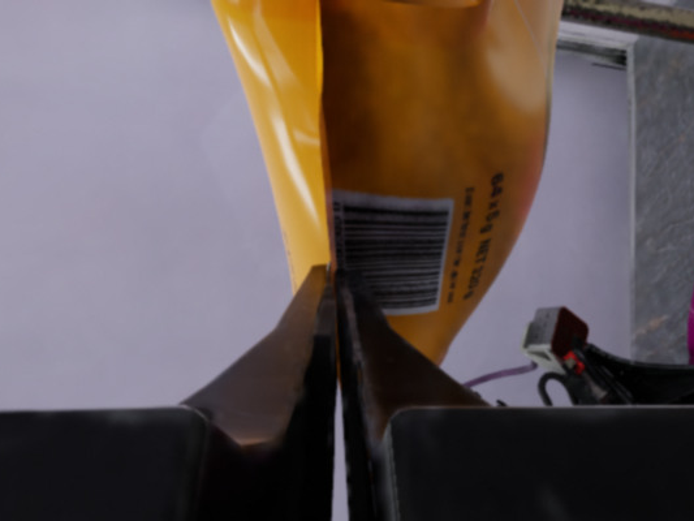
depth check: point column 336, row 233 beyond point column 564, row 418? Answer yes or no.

Yes.

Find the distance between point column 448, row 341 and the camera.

Approximately 19.2 cm.

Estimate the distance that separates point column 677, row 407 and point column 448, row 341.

Approximately 15.7 cm.

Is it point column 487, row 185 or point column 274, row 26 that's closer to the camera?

Point column 274, row 26.

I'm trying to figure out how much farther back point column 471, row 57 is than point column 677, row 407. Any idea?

Approximately 7.8 cm.

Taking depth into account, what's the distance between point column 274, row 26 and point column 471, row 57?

Approximately 3.2 cm.

